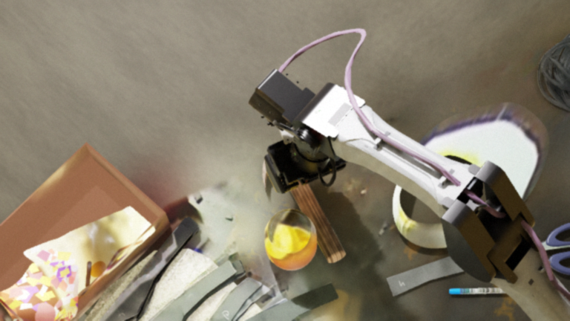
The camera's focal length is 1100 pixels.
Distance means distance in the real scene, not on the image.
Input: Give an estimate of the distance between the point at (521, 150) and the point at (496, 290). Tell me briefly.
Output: Approximately 0.22 metres.
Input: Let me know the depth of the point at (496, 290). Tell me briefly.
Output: It's roughly 1.58 metres from the lens.
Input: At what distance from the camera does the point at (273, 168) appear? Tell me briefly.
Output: 1.55 metres.
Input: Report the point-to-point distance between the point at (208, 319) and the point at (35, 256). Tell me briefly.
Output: It's about 0.26 metres.
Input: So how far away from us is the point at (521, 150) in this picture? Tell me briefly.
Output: About 1.67 metres from the camera.
